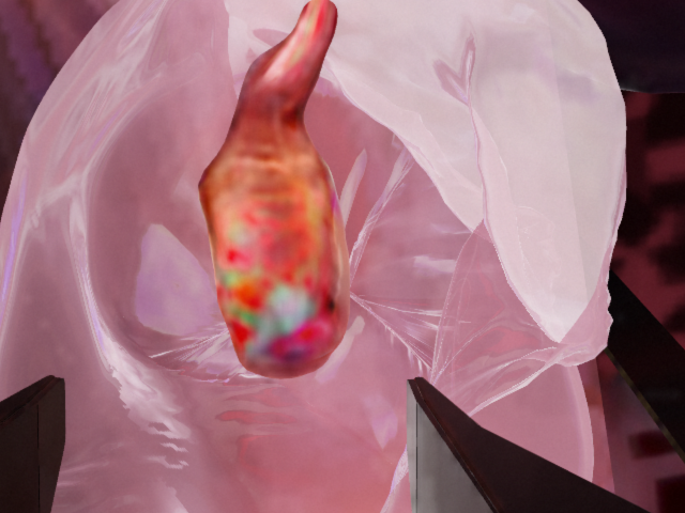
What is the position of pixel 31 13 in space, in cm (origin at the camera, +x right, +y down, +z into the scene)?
(-11.2, -8.8, 28.8)

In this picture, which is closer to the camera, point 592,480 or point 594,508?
point 594,508

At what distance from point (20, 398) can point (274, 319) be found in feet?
0.555

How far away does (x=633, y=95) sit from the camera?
3.651ft

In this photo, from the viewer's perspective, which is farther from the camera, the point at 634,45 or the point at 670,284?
the point at 670,284

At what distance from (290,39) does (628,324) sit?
24.82 inches

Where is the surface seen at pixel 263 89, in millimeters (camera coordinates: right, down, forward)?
(-26, -56, 272)

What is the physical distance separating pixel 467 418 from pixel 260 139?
177 millimetres

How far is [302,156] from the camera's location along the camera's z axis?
27.5cm

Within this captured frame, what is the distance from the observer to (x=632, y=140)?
1136mm

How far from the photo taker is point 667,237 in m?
1.192

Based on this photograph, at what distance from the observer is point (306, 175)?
27.4 centimetres

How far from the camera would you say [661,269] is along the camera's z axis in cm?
121.0

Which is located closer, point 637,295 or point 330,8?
point 330,8

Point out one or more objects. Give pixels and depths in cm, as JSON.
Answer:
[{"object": "plump tapered food", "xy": [290, 233], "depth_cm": 27.4}]

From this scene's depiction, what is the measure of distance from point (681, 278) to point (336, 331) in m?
1.039

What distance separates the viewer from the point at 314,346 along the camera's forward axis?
0.983ft

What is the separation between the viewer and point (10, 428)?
0.363 feet
